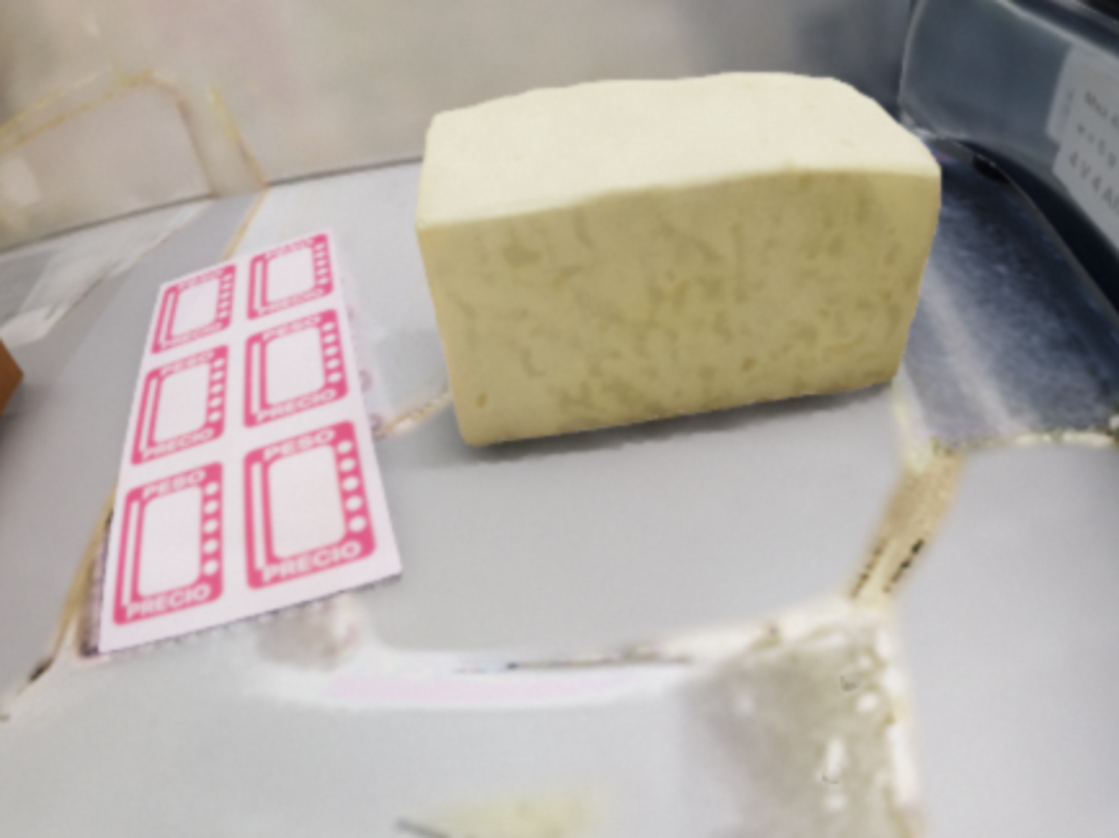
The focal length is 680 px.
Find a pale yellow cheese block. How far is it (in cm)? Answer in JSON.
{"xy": [599, 300], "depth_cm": 14.0}
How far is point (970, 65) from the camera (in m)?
0.199
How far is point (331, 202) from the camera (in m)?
0.285
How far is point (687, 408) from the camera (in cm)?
16.3
